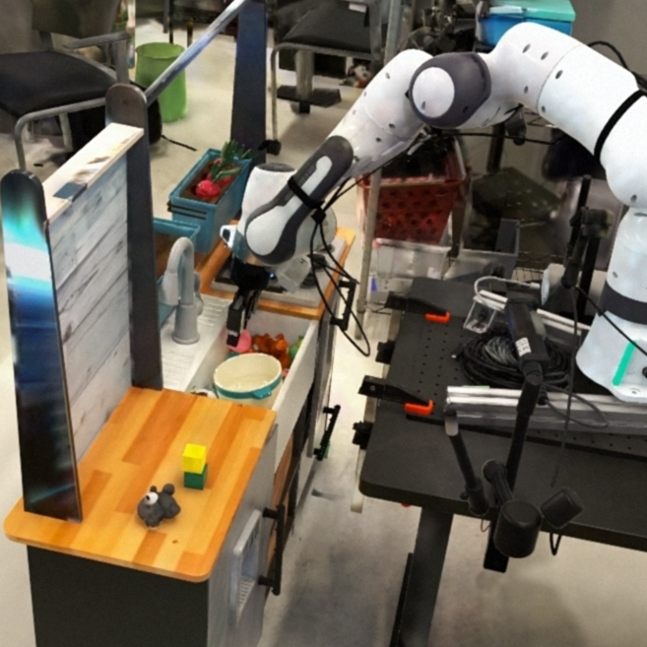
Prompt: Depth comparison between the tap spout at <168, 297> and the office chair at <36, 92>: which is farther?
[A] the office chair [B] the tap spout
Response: [A] the office chair

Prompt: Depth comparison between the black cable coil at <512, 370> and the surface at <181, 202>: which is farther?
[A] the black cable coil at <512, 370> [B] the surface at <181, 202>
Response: [B] the surface at <181, 202>

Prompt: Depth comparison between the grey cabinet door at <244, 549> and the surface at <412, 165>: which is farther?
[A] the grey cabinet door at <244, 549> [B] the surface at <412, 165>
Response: [B] the surface at <412, 165>

